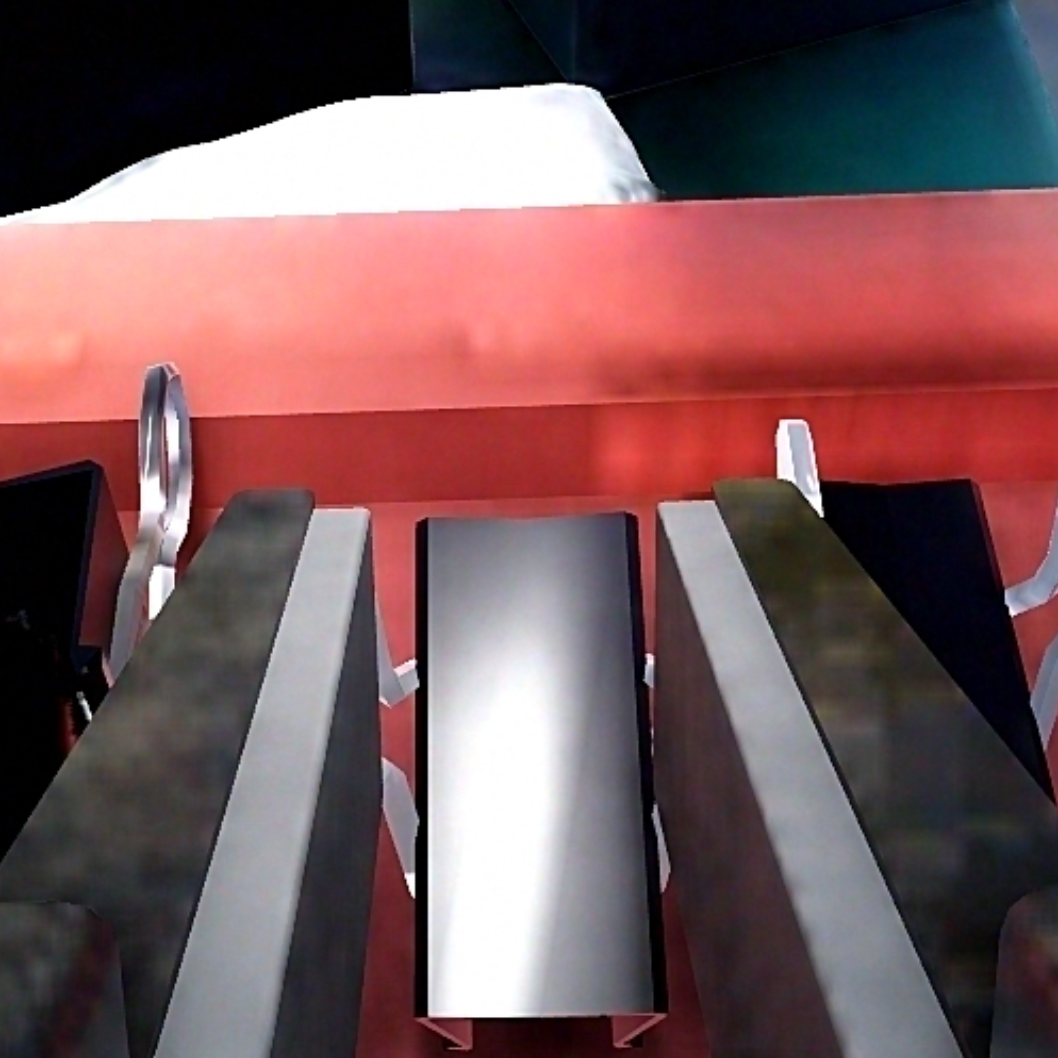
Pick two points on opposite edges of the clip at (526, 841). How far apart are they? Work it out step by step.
Physical size ≈ 3.2 cm
Edge pixels: (513, 519), (534, 1017)
Apparent size = √((534 - 513)² + (1017 - 519)²) = 498 px
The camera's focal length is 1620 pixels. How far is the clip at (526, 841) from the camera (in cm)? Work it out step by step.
Distance = focal length × physical size / apparent size = 1620 × 3.2 / 498 = 10.4 cm
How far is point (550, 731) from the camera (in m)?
0.103
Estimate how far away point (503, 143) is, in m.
0.296
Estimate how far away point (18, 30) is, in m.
0.280
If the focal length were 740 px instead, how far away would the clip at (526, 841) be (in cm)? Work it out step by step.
Distance = focal length × physical size / apparent size = 740 × 3.2 / 498 = 4.8 cm
